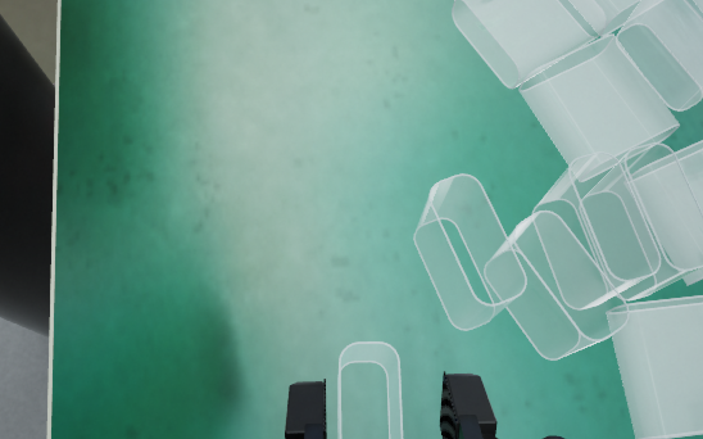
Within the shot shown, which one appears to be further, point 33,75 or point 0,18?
point 33,75

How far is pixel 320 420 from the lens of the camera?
0.154m

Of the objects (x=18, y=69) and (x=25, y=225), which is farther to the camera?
(x=25, y=225)

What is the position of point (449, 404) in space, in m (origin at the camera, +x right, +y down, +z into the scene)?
(0.023, 0.042, 0.161)

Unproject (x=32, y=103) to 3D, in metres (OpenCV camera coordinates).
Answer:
(-0.146, -0.053, 0.321)

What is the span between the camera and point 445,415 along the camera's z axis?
0.166 meters

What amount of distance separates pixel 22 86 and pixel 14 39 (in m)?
0.025

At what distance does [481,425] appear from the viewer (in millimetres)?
152

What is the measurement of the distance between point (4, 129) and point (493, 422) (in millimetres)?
245

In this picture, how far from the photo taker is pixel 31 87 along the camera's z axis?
0.321m

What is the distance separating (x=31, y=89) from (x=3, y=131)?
0.105ft

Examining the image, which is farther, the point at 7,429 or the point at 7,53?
the point at 7,429

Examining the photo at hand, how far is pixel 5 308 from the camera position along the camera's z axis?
0.428 m

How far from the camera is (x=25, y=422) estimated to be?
0.631 m

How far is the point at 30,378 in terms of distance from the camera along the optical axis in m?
0.643

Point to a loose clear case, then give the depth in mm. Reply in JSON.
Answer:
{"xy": [550, 307], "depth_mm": 208}

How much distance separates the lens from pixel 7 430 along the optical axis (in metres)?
0.628

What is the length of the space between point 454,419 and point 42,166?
0.261 meters
